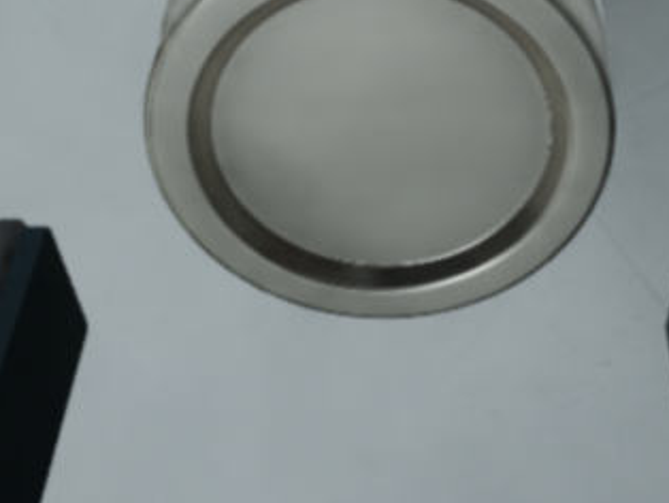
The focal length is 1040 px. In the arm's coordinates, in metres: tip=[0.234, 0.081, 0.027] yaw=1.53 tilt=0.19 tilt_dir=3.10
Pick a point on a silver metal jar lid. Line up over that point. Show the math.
Silver metal jar lid: pixel (444, 56)
Where the gripper would land: (380, 142)
Gap right in the image ~ 0.009 m
Gap up in the image ~ 0.015 m
Image right, in the arm's axes = (cos(yaw), sin(yaw)) = (cos(1.53), sin(1.53)) = (0.041, 0.999)
Image up, in the arm's axes = (-sin(yaw), cos(yaw)) = (-0.999, 0.041)
Move = gap right * image right + gap up * image up = 0.009 * (0.041, 0.999) + 0.015 * (-0.999, 0.041) = (-0.015, 0.010) m
Target = tip + move = (0.234, 0.081) + (-0.015, 0.010) = (0.219, 0.091) m
Distance to move = sqrt((-0.015)**2 + 0.010**2) = 0.018 m
Lined up before the move (within 0.02 m)? 0.018 < 0.02, so yes
